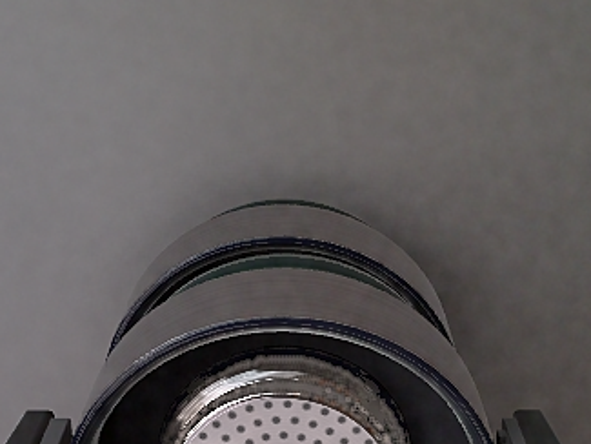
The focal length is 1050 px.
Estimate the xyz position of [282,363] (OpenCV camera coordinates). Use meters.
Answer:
(-0.002, 0.022, 0.163)

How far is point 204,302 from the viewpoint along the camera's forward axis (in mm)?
157

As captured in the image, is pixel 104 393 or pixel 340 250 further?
pixel 340 250

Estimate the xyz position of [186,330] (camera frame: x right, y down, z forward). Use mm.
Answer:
(-16, 16, 150)

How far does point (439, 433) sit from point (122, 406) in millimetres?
52

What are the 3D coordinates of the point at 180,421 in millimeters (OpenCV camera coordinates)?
(-18, 32, 165)

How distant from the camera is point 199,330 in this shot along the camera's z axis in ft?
0.486

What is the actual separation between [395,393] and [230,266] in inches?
1.40

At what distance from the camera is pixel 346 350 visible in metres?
0.168

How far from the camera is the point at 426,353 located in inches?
6.00

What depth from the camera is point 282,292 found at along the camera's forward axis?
156mm

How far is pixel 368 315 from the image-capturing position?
0.154 metres

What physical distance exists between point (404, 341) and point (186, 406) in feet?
0.124

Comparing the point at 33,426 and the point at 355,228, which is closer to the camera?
the point at 33,426

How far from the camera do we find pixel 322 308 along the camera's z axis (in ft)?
0.497

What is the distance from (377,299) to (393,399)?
20 millimetres

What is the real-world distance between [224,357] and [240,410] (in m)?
0.011

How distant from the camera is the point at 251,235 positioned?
188 mm

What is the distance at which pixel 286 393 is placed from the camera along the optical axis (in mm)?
159

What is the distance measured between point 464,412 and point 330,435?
0.022 m
